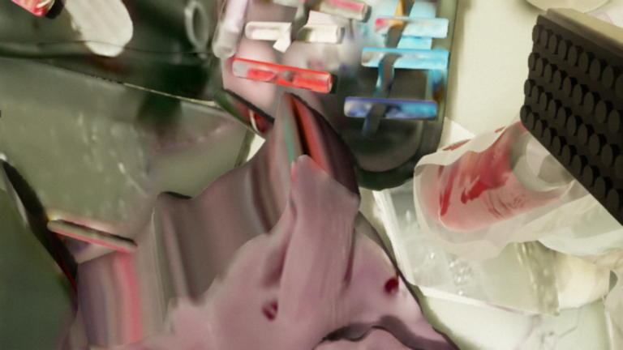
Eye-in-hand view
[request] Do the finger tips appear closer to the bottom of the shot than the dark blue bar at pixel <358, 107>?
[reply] no
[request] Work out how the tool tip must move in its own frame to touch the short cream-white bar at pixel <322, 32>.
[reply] right by 2.7 cm, then down by 5.1 cm, then forward by 25.6 cm
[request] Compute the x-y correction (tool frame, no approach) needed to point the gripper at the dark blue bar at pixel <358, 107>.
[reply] right by 4.5 cm, then down by 8.5 cm
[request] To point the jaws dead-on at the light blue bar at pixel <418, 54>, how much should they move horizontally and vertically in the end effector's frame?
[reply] right by 7.8 cm, then down by 5.8 cm
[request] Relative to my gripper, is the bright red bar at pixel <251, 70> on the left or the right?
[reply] left
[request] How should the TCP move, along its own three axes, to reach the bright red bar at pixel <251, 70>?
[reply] left by 1.5 cm, then down by 7.3 cm, then forward by 25.4 cm
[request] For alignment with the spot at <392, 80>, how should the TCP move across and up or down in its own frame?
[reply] right by 6.5 cm, then down by 7.3 cm
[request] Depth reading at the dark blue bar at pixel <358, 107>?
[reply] about 37.0 cm
